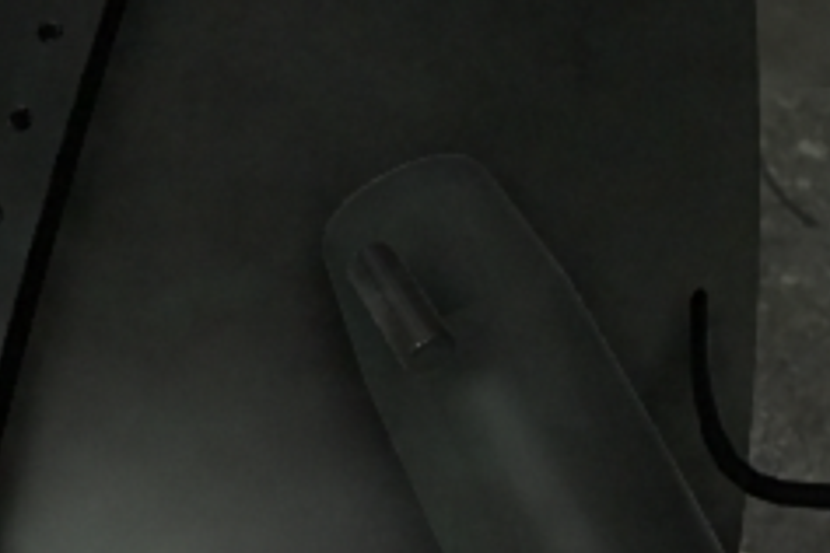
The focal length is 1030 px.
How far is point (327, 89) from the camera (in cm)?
26.9
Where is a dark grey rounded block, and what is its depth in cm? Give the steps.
Pixel: (450, 320)
Edge pixels: (406, 474), (619, 367)
Apparent span = sqrt((619 - 406)^2 + (474 - 367)^2) = 238 px
Actual span: about 4.8 cm
Depth = focal length * actual span / apparent span = 1030 * 4.8 / 238 = 20.8 cm
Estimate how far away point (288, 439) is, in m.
0.232
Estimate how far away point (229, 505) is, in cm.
22.6
